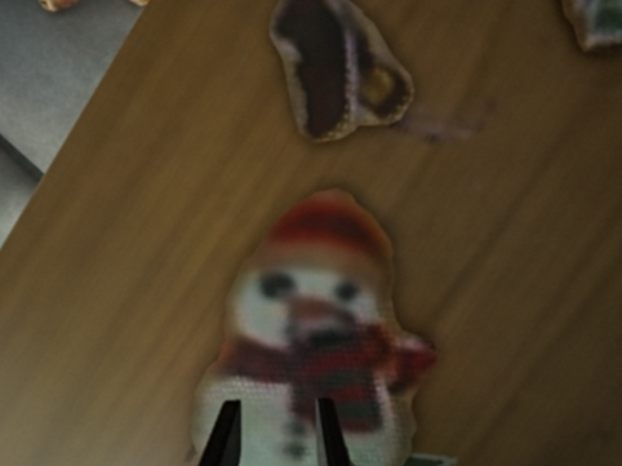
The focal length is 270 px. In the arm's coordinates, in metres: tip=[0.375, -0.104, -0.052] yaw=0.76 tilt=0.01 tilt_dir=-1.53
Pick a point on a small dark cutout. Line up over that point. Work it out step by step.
Small dark cutout: pixel (327, 62)
Going straight down, the gripper lands at: (281, 383)
Error right in the picture ≈ 0.020 m
Error up in the picture ≈ 0.145 m
Picture right, in the arm's axes = (cos(yaw), sin(yaw)) = (cos(0.76), sin(0.76)) = (0.725, 0.689)
Picture up, in the arm's axes = (-sin(yaw), cos(yaw)) = (-0.689, 0.725)
Move = error right * picture right + error up * picture up = 0.020 * (0.725, 0.689) + 0.145 * (-0.689, 0.725) = (-0.085, 0.119) m
Goal = tip + move = (0.375, -0.104) + (-0.085, 0.119) = (0.290, 0.015) m
Distance to move = sqrt((-0.085)^2 + 0.119^2) = 0.146 m
Lined up to begin with (within 0.02 m)? 0.146 >= 0.02, so no
